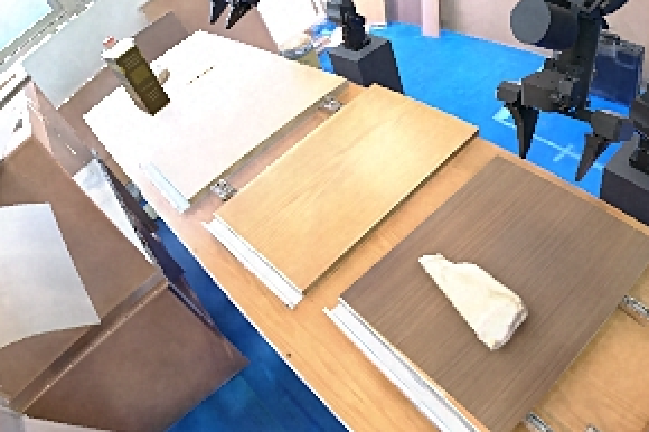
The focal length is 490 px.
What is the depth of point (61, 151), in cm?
159.0
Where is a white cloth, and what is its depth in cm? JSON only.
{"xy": [491, 307], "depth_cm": 69.1}
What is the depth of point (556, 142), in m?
1.699
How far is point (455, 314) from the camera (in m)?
0.737
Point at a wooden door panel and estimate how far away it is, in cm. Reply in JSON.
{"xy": [347, 200], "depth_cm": 95.4}
